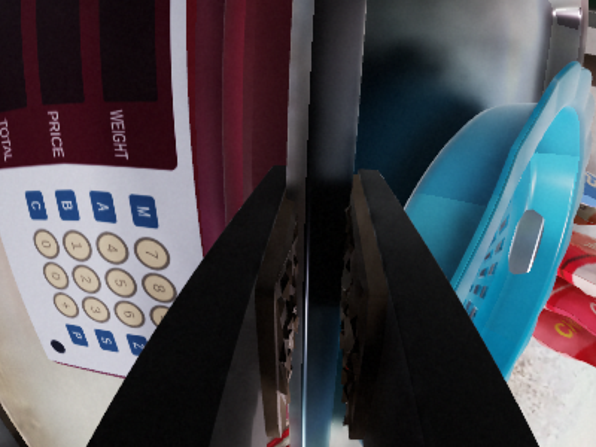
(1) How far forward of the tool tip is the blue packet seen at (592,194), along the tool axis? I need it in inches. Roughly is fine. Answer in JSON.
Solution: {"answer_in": 11}
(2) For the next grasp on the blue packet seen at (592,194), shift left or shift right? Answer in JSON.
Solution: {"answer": "right"}
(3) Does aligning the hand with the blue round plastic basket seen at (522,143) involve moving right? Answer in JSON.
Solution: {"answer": true}
